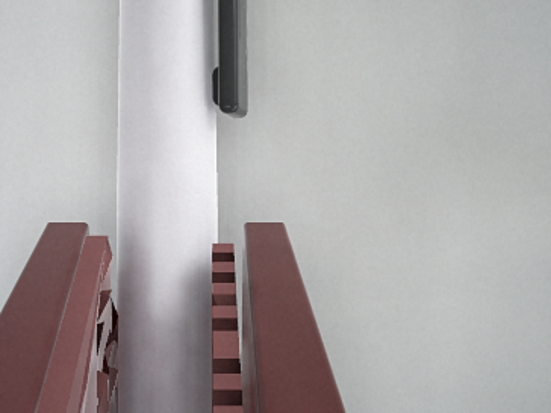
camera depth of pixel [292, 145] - 12.4 centimetres
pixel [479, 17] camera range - 12.7 centimetres
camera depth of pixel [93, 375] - 7.2 centimetres
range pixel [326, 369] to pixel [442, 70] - 6.9 centimetres
